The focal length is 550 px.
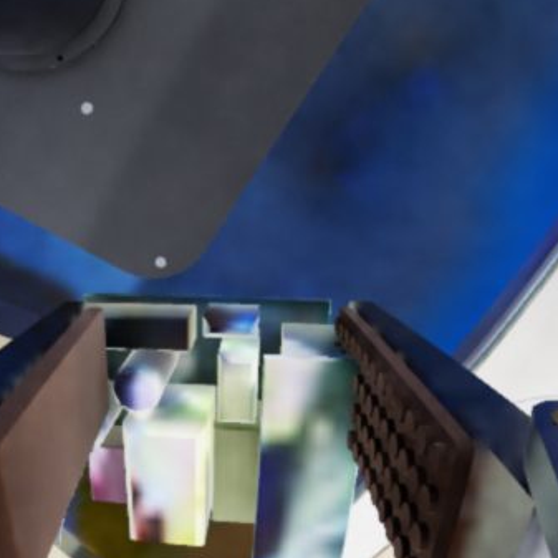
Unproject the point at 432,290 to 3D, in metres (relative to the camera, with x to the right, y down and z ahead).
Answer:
(0.309, 0.017, 1.077)

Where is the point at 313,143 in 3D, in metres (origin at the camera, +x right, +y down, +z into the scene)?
(0.065, -0.237, 0.947)

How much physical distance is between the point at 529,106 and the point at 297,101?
62.7cm

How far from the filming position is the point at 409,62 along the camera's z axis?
909 millimetres

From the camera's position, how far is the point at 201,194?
583 millimetres

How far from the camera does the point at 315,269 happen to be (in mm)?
1035

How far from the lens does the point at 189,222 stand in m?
0.593

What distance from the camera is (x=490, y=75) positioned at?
92.9cm

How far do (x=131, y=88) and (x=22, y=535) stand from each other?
0.548 metres

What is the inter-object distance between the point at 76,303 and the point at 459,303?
1.082m

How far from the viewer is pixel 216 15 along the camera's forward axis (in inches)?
20.28

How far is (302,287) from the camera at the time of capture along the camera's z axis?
1.046 metres

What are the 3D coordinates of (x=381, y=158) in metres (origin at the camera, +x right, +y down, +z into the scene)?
(0.187, -0.218, 0.969)

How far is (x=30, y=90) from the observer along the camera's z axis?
0.517 m

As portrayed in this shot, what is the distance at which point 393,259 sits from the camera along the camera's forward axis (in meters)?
1.043
